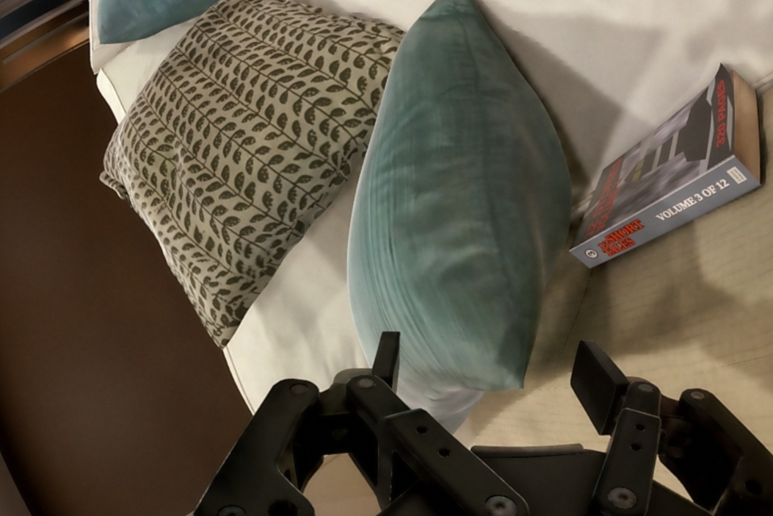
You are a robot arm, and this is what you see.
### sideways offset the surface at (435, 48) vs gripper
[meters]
0.018m to the left, approximately.

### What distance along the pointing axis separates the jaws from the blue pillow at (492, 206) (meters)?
About 0.056m, forward only.

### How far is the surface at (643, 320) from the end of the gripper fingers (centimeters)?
12.7cm in a straight line.

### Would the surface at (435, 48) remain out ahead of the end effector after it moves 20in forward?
No

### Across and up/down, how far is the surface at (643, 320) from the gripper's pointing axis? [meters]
Shift 0.111m to the right and 0.014m down.

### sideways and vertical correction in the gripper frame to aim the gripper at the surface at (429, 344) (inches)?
It's 0.9in to the left and 0.7in down in the gripper's frame.

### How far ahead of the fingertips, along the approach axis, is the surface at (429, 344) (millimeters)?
Something like 44mm.

